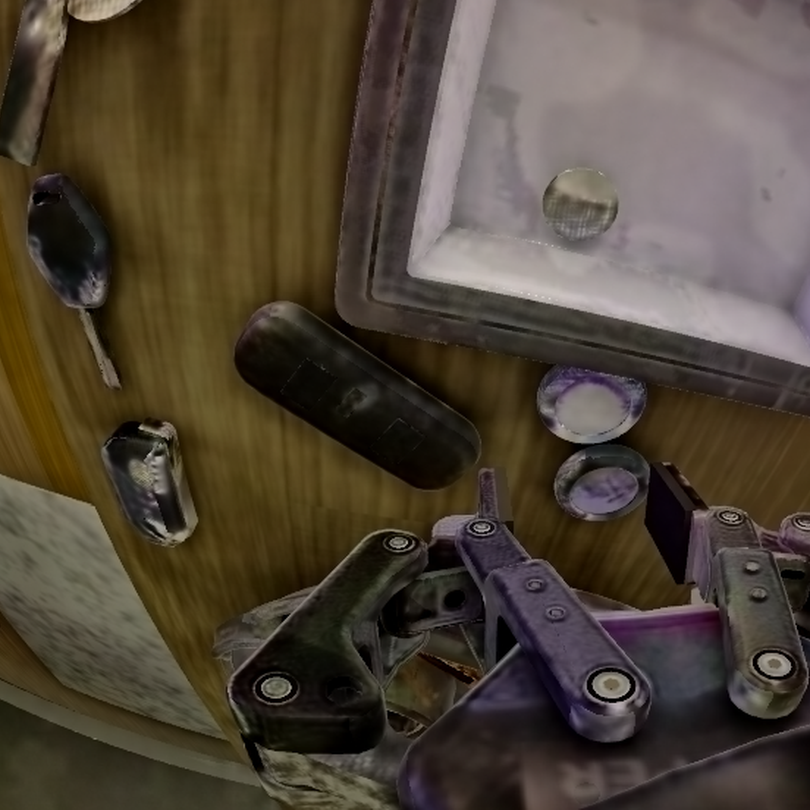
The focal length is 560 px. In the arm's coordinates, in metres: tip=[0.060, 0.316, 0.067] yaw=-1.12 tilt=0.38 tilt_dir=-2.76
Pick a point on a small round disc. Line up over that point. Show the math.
Small round disc: at (589, 496)
Where the gripper would land: (567, 438)
Gap right in the image ≈ 0.012 m
Gap up in the image ≈ -0.029 m
Image right, in the arm's axes = (cos(yaw), sin(yaw)) = (cos(-1.12), sin(-1.12)) = (0.436, -0.900)
Image up, in the arm's axes = (-sin(yaw), cos(yaw)) = (0.900, 0.436)
Move = gap right × image right + gap up × image up = 0.012 × (0.436, -0.900) + (-0.029) × (0.900, 0.436) = (-0.021, -0.023) m
New position = tip + move = (0.060, 0.316) + (-0.021, -0.023) = (0.039, 0.293) m
Length of the move = √((-0.021)² + (-0.023)²) = 0.031 m
Lined up before moving (within 0.02 m)? 0.031 ≥ 0.02, so no
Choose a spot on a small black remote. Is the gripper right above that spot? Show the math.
Small black remote: at (308, 388)
Where the gripper would land: (567, 438)
Gap right in the image ≈ -0.085 m
Gap up in the image ≈ 0.024 m
Image right, in the arm's axes = (cos(yaw), sin(yaw)) = (cos(-1.12), sin(-1.12)) = (0.436, -0.900)
Image up, in the arm's axes = (-sin(yaw), cos(yaw)) = (0.900, 0.436)
Move = gap right × image right + gap up × image up = -0.085 × (0.436, -0.900) + 0.024 × (0.900, 0.436) = (-0.015, 0.087) m
New position = tip + move = (0.060, 0.316) + (-0.015, 0.087) = (0.045, 0.403) m
Length of the move = √((-0.015)² + 0.087²) = 0.088 m
Lined up (within 0.02 m)? 0.088 ≥ 0.02, so no
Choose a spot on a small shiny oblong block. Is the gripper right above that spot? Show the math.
Small shiny oblong block: at (153, 476)
Where the gripper would land: (567, 438)
Gap right in the image ≈ -0.163 m
Gap up in the image ≈ -0.021 m
Image right, in the arm's axes = (cos(yaw), sin(yaw)) = (cos(-1.12), sin(-1.12)) = (0.436, -0.900)
Image up, in the arm's axes = (-sin(yaw), cos(yaw)) = (0.900, 0.436)
Move = gap right × image right + gap up × image up = -0.163 × (0.436, -0.900) + (-0.021) × (0.900, 0.436) = (-0.090, 0.138) m
New position = tip + move = (0.060, 0.316) + (-0.090, 0.138) = (-0.030, 0.454) m
Length of the move = √((-0.090)² + 0.138²) = 0.165 m
Lined up (within 0.02 m)? 0.165 ≥ 0.02, so no
